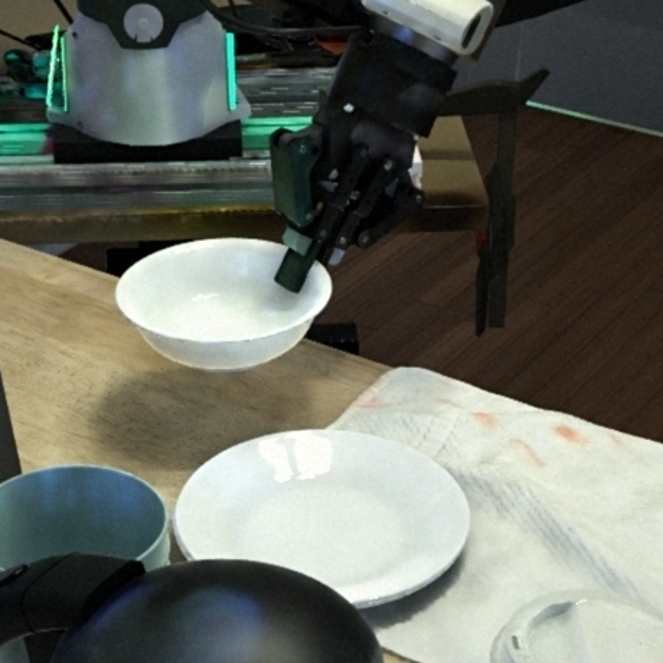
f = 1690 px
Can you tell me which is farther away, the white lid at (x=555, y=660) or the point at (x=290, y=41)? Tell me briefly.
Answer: I think the point at (x=290, y=41).
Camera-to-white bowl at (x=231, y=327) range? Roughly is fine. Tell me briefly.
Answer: I'd estimate 110 cm.
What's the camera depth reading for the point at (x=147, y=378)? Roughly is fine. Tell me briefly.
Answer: Looks like 117 cm.
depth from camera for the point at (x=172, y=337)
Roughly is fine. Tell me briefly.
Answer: It's roughly 102 cm from the lens.
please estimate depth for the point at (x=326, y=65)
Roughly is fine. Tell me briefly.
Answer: I'd say 176 cm.
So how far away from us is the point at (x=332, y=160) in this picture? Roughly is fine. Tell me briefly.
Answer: Close to 108 cm.
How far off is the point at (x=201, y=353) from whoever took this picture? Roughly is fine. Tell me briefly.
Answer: It's roughly 104 cm from the lens.
